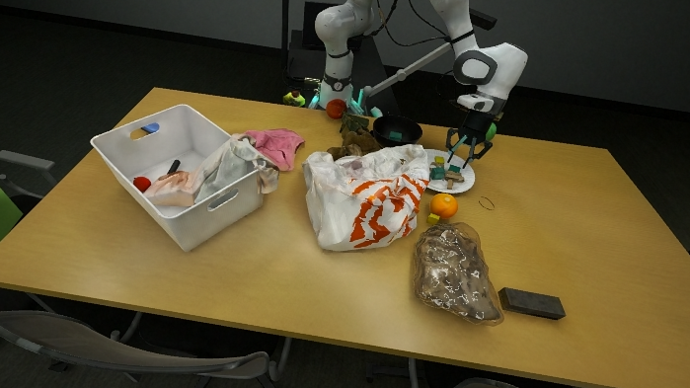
From the lens, the dark rectangular block located at (540,305) is about 77.8 centimeters away.
Measured from the camera, the spot at (493,209) is 103.8 centimeters away.
The actual distance between the spot at (569,171) and the dark rectangular block located at (540,305) is close to 66.4 centimeters.
Between the white plastic bin located at (124,159) and the spot at (372,343), the one that lies farther from the camera is the white plastic bin located at (124,159).
The range from the camera to the spot at (249,106) is 126.6 centimeters.
From the viewpoint of this photo, the spot at (132,212) is 80.8 centimeters away.
In this image, the depth of the spot at (218,99) is roughly 127.2 centimeters.
